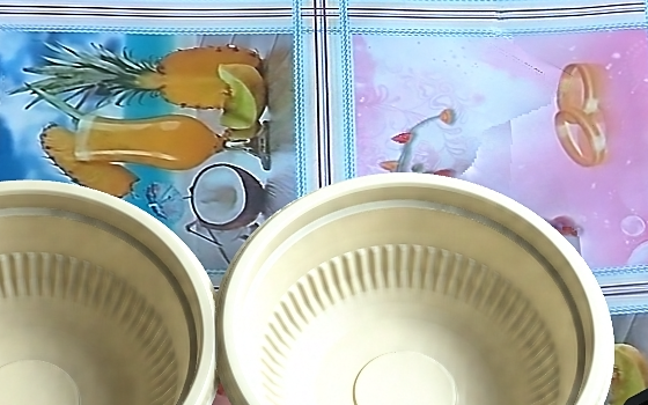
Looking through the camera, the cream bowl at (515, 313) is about 46 inches away.
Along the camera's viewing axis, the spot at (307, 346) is 46 inches out.
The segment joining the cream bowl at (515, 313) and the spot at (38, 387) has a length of 7 inches.
